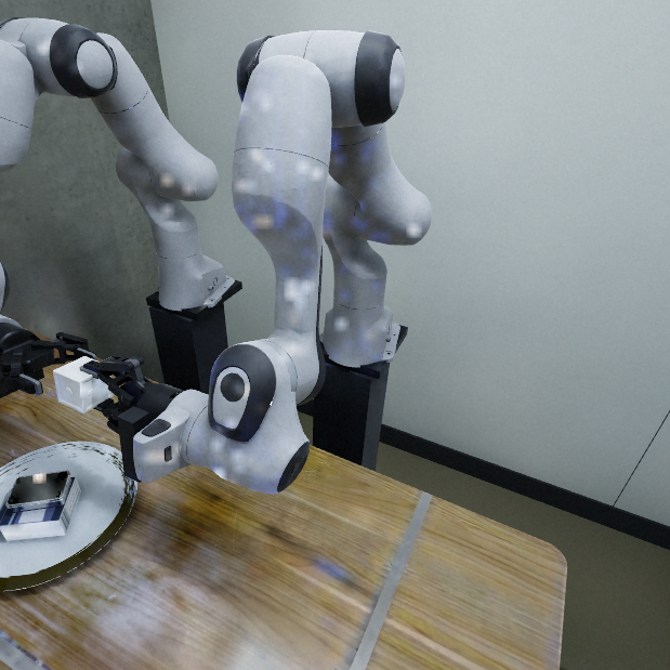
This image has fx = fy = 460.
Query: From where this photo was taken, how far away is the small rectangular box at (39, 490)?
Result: Estimated at 26.6 inches.
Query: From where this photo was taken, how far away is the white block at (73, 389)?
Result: Estimated at 24.9 inches.
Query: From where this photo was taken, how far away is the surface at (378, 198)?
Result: Estimated at 31.4 inches.
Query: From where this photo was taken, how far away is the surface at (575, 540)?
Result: Estimated at 66.3 inches.
